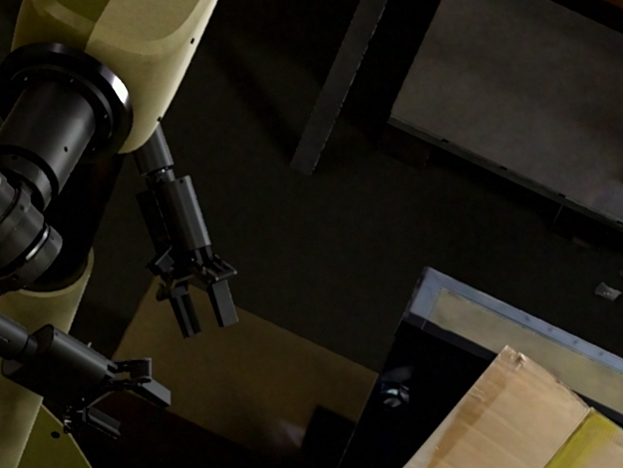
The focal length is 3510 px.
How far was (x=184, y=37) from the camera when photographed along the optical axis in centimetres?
399.8

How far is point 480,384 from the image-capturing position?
478.6 cm

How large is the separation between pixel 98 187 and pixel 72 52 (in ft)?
1.223

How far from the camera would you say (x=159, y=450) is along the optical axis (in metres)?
5.343

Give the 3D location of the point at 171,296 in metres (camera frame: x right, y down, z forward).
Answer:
(-0.182, 0.082, 4.561)

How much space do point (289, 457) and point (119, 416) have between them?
268 millimetres

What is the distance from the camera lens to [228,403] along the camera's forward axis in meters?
5.317

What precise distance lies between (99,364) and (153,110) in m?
0.441

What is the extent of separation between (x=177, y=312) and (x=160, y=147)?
221 mm

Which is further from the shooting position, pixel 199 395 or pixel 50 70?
pixel 199 395

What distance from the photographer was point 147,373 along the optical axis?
439.7cm

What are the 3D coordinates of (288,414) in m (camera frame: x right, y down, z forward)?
(-0.035, 0.275, 5.337)

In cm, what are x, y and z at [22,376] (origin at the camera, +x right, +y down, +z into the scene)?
(-36.1, 17.8, 437.4)

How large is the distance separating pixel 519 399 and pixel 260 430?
25.09 inches

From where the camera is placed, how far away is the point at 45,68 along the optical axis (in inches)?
155.42

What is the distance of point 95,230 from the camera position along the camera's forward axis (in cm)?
437.5

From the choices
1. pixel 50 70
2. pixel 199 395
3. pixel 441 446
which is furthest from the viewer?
pixel 199 395

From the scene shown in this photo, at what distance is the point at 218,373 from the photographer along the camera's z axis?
210.58 inches

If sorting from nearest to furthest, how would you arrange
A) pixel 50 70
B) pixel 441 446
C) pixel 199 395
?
1. pixel 50 70
2. pixel 441 446
3. pixel 199 395

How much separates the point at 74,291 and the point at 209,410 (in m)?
0.894

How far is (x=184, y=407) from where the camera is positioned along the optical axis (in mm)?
5288
